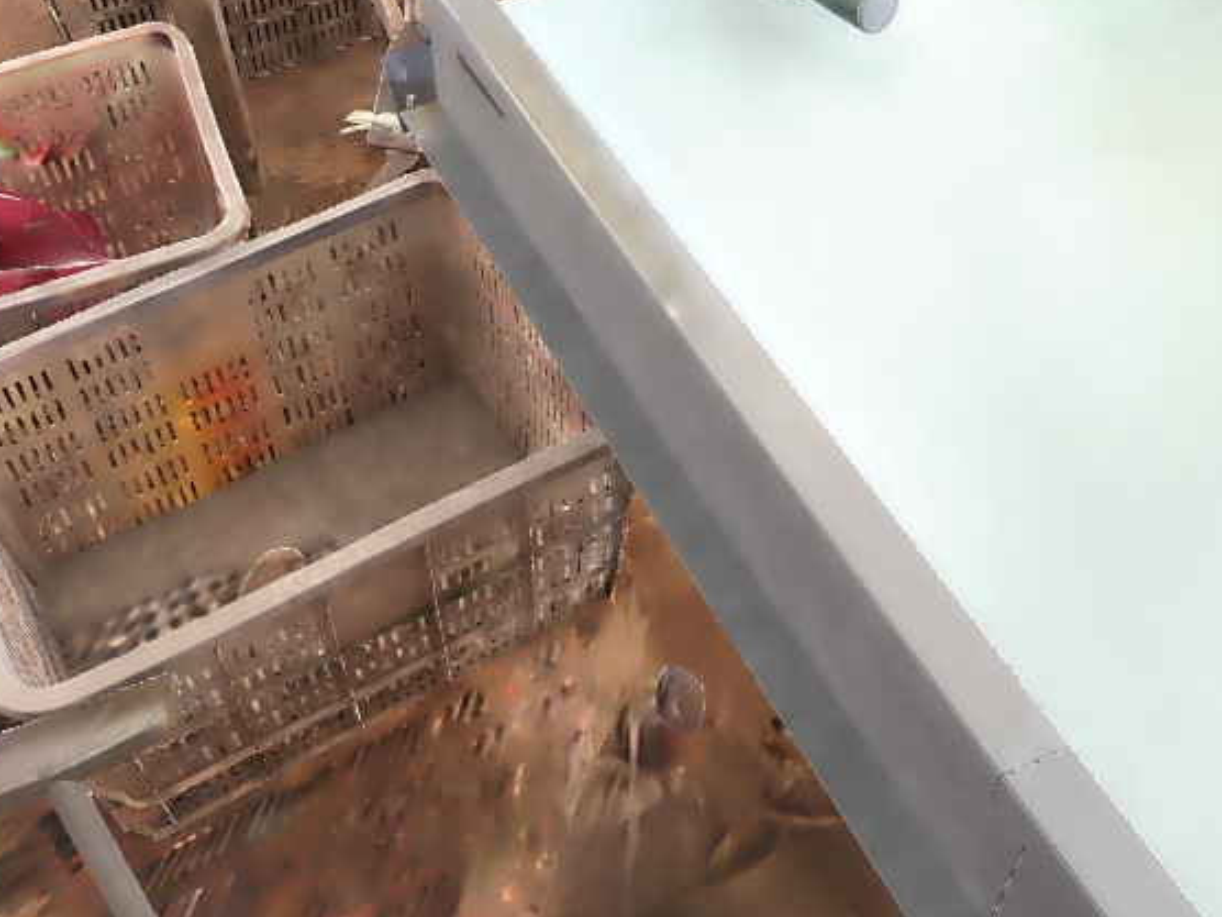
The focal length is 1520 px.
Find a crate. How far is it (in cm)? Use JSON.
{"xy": [473, 528], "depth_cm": 118.9}
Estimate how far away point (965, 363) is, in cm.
89.5
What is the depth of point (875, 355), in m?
0.906
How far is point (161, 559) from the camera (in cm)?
144.5
